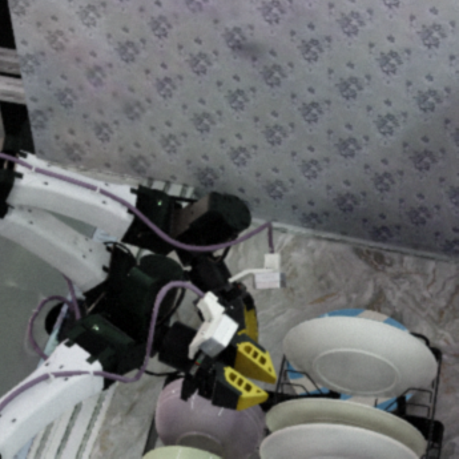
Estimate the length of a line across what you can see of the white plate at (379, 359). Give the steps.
True size: about 19.6 cm
Edge pixels: (283, 344), (436, 369)
Size in the image = sqrt((436 - 283)^2 + (369 - 344)^2) = 155 px
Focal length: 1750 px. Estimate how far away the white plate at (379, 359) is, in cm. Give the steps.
Distance from the camera = focal length * true size / size in the image = 1750 * 19.6 / 155 = 221.3 cm
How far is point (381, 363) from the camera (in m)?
2.234
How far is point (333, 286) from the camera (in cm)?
272.7
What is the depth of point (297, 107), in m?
2.671
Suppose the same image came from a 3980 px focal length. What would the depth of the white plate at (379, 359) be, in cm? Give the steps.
Distance from the camera = focal length * true size / size in the image = 3980 * 19.6 / 155 = 503.3 cm
